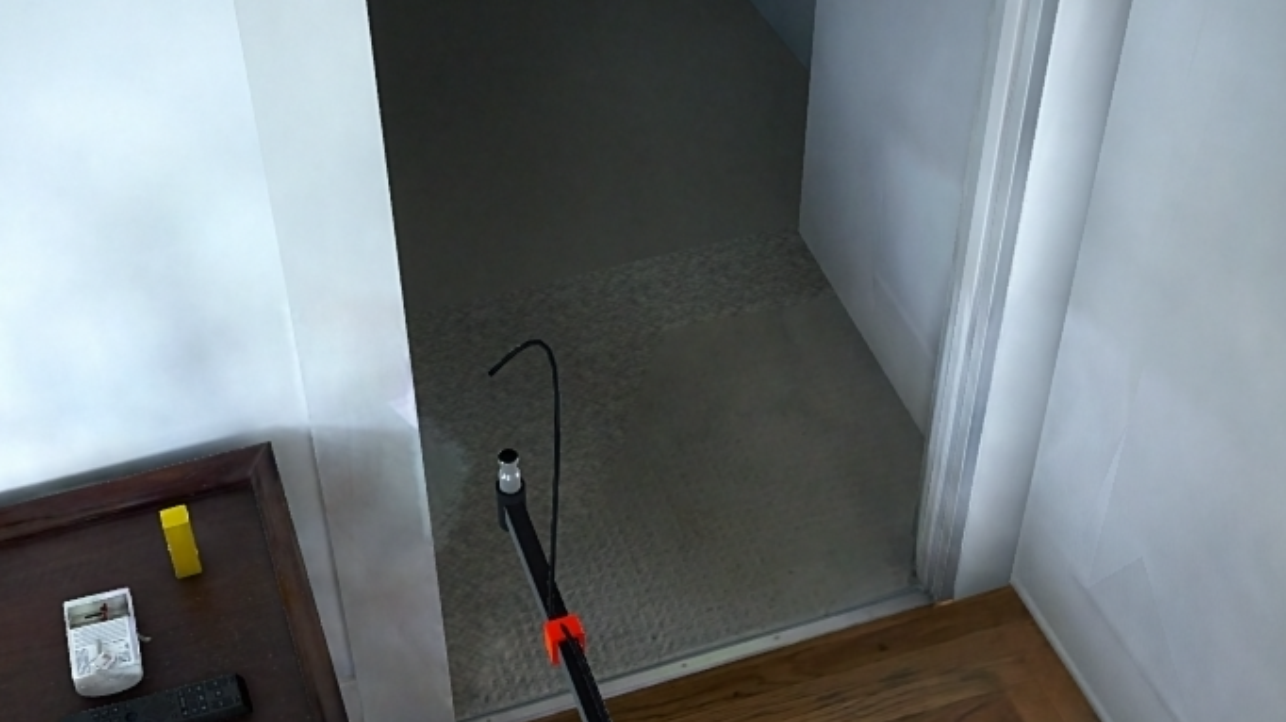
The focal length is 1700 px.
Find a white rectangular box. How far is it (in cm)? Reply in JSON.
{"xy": [100, 634], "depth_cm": 171.9}
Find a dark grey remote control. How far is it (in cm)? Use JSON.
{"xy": [215, 702], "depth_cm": 167.2}
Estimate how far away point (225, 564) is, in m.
1.835
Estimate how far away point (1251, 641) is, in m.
1.991
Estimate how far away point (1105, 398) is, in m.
2.195
